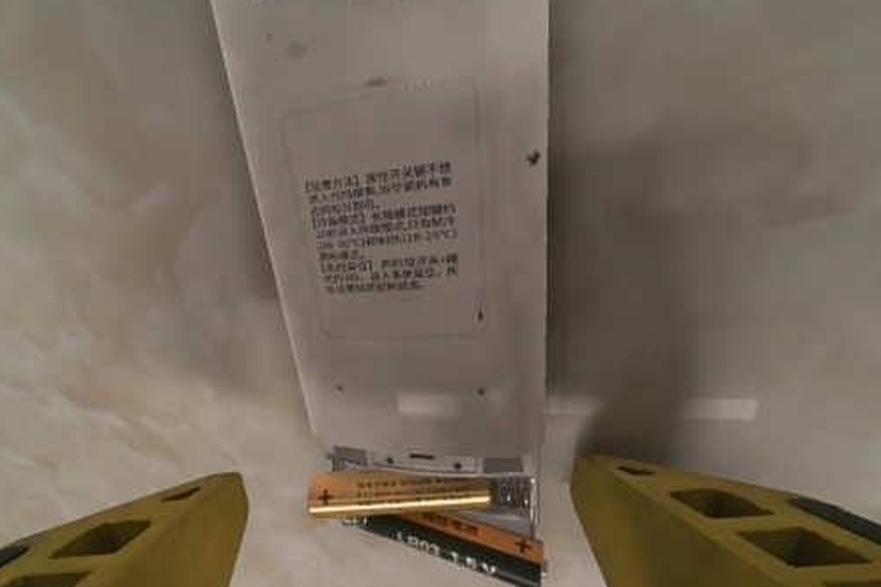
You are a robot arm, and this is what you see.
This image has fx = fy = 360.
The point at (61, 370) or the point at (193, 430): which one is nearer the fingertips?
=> The point at (193, 430).
